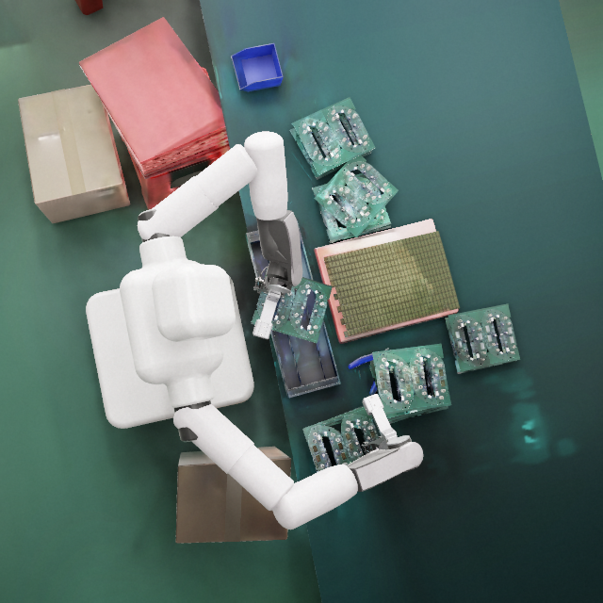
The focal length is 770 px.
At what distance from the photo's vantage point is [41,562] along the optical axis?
2.772 m

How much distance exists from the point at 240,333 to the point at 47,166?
87.2 centimetres

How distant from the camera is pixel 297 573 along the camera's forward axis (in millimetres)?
2893

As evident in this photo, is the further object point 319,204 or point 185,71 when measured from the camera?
point 185,71

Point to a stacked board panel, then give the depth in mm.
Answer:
(414,358), 2113 mm

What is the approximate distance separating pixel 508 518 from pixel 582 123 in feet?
4.123

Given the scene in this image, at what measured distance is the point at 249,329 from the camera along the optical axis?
2970mm

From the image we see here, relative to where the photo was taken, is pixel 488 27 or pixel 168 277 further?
pixel 488 27

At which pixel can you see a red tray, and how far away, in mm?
(150, 101), 2503 mm

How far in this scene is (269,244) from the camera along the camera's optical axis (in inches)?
71.78

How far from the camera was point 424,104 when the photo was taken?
7.811 feet

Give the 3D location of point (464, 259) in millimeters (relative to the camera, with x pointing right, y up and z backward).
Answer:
(497, 128, -2343)

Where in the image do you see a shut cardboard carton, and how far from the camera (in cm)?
(76, 126), 264.0 cm

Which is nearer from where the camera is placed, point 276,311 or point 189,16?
point 276,311

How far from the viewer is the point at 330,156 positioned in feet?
7.581

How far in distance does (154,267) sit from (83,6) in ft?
5.659

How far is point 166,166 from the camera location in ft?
8.500

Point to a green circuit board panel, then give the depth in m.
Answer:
[301,294], 2.183 m

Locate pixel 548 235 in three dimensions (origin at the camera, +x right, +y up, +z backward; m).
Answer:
(0.771, 0.207, -2.390)

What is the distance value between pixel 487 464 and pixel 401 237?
2.364 ft

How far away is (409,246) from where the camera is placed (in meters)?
2.292
